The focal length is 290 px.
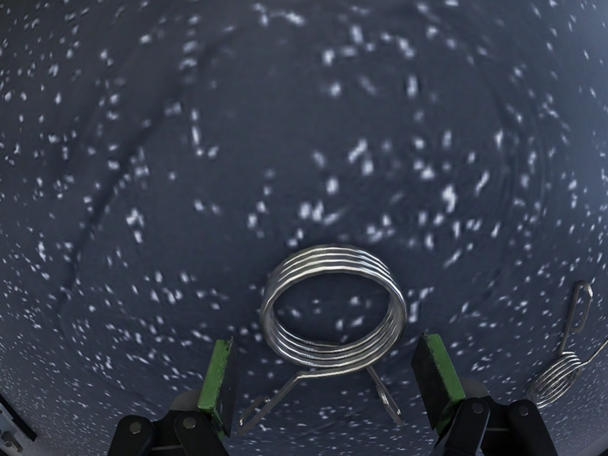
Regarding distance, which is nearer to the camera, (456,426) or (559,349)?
(456,426)

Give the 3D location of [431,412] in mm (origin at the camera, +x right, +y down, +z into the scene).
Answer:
(52, 75, 93)

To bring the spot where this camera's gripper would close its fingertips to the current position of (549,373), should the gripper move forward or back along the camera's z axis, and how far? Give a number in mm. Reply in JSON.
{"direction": "forward", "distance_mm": 21}

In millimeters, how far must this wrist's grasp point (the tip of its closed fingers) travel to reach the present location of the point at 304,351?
13

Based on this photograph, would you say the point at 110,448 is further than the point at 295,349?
No

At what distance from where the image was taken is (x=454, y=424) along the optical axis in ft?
0.23

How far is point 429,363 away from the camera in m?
0.10

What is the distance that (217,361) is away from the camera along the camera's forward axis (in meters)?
0.10

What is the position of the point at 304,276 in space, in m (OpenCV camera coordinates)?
(0.000, 0.016, 0.096)

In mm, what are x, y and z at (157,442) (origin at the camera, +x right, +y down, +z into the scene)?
(-48, 71, 68)

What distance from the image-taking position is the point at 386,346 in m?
0.11

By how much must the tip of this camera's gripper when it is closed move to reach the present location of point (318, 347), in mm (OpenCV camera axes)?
(-4, 5, 0)

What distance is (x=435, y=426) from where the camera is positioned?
0.09 meters

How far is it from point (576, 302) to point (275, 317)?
0.19m

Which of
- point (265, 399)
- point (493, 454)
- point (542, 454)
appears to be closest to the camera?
point (542, 454)

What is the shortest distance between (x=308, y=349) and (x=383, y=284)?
5.3 centimetres

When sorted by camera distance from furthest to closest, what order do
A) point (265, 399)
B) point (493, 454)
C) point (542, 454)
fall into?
point (265, 399), point (493, 454), point (542, 454)

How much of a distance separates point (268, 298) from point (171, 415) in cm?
5.7

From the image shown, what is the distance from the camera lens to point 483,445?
0.07 meters

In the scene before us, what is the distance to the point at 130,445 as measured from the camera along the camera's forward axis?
0.200 feet

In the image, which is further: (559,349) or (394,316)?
(559,349)

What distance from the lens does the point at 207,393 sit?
8.7cm

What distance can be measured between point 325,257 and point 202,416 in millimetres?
69

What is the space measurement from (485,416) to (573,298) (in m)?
0.13

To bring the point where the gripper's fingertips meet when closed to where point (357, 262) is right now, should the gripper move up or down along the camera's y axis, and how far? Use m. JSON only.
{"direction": "up", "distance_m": 0.040}

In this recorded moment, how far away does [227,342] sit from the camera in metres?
0.11

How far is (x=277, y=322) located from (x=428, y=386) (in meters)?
0.07
